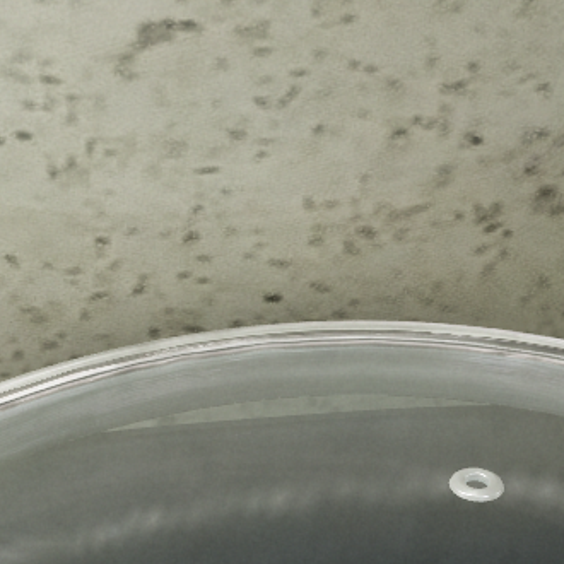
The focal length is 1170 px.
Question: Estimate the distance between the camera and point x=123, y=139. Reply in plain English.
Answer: The z-distance from the camera to point x=123, y=139 is 23.1cm.

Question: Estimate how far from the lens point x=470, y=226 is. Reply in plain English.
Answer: The depth at point x=470, y=226 is 25.0cm.

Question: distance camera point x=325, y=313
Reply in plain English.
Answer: The depth at point x=325, y=313 is 25.9cm.

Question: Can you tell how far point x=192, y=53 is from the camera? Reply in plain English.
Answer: Point x=192, y=53 lies at roughly 22.3cm from the camera.

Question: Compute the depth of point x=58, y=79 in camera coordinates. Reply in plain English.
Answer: Measured from the camera, point x=58, y=79 is 22.3cm away.

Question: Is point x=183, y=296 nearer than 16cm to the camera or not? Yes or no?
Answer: No

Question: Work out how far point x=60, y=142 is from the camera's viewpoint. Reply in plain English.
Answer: Point x=60, y=142 is at a depth of 23.0cm.

